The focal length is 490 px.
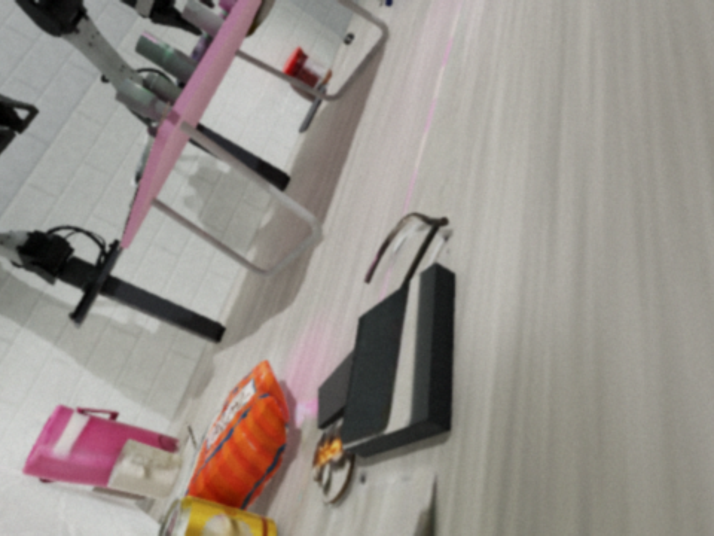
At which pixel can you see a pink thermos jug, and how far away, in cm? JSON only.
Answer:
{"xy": [81, 463], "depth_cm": 89.1}

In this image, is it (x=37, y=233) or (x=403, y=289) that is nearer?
(x=403, y=289)

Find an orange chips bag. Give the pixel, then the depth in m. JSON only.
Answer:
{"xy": [252, 459], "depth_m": 0.496}

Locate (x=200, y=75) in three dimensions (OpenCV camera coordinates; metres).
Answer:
(-0.222, -0.273, 0.677)

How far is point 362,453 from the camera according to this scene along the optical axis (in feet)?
1.287

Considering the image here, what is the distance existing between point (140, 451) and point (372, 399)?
0.686 metres

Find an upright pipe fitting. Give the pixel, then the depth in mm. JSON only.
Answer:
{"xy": [200, 18], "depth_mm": 740}

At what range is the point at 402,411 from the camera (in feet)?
1.143

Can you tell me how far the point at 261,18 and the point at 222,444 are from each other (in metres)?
1.062

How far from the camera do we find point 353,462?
1.325 ft

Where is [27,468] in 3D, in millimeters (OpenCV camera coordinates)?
(-603, 366, 861)

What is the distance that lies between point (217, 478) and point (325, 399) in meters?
0.134

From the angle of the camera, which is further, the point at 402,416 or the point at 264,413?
the point at 264,413

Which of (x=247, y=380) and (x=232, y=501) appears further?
(x=247, y=380)

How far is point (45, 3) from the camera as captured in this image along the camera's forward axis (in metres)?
0.932

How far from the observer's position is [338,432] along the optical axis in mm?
433

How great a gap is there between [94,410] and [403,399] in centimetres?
87.7

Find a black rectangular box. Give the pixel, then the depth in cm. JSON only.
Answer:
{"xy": [411, 341], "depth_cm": 38.1}

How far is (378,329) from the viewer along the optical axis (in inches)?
17.14

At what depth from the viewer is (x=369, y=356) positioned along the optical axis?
0.427 m

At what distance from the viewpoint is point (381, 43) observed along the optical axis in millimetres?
1083
